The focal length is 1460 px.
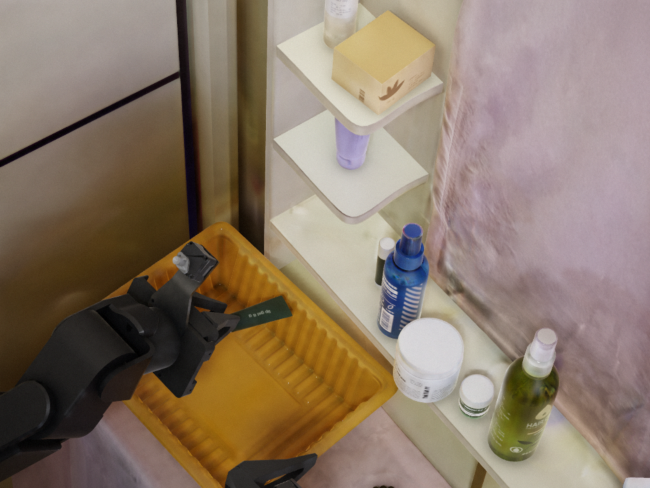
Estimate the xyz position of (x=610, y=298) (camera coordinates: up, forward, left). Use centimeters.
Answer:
(-4.3, 116.7, -22.9)

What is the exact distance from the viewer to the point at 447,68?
123.3cm

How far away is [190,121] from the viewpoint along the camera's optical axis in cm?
165.3

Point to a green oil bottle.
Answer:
(514, 422)

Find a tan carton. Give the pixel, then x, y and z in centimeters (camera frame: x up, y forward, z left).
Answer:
(363, 65), at (14.8, 120.4, -3.2)

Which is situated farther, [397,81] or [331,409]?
[331,409]

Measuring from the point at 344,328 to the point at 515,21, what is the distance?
1.668ft

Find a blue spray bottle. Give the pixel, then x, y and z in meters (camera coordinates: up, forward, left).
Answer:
(405,304), at (-0.055, 1.341, -0.074)

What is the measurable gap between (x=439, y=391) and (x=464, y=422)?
0.127 feet

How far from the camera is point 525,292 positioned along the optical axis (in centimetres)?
127.1

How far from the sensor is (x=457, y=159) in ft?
4.122

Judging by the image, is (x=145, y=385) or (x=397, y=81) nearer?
(x=397, y=81)

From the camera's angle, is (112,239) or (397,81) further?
(112,239)

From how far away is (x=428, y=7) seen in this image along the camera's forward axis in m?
1.211

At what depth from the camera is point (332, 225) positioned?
1470 mm

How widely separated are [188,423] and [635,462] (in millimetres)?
439

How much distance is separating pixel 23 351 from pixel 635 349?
0.858 meters

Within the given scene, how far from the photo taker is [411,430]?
1.451 metres

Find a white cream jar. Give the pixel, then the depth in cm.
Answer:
(413, 391), 134.2 cm

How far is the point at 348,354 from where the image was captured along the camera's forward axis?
4.663 ft

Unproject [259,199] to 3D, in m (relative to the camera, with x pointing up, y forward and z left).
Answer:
(0.054, 1.780, 0.080)
